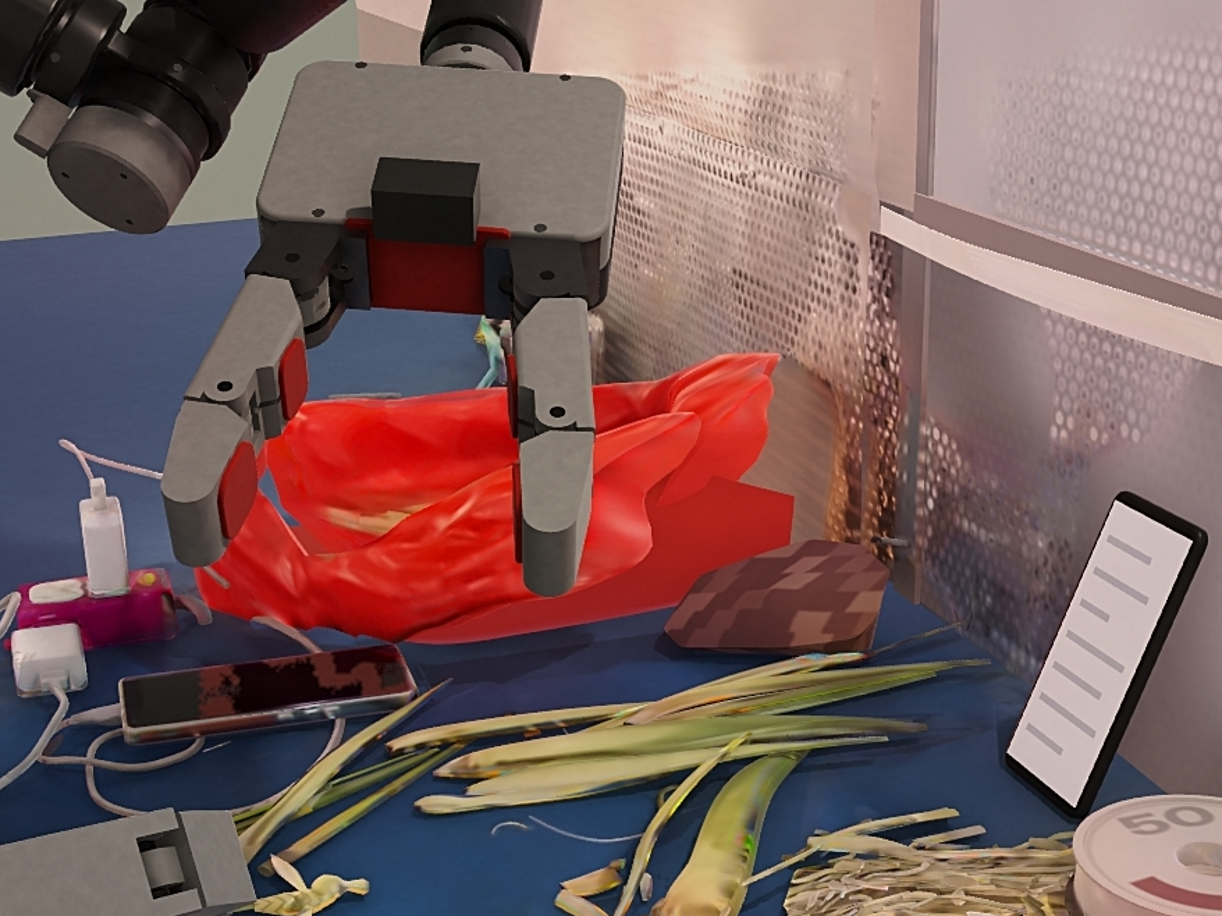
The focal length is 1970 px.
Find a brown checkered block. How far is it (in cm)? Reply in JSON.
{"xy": [806, 592], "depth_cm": 119.9}
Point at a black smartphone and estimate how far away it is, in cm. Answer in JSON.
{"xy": [220, 713], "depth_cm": 111.8}
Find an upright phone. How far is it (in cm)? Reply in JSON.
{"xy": [1121, 596], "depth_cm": 99.7}
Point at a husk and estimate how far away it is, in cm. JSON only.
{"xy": [344, 788], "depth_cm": 105.0}
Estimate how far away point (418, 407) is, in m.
1.373
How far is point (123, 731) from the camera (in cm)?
113.1
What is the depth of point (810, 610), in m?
1.189
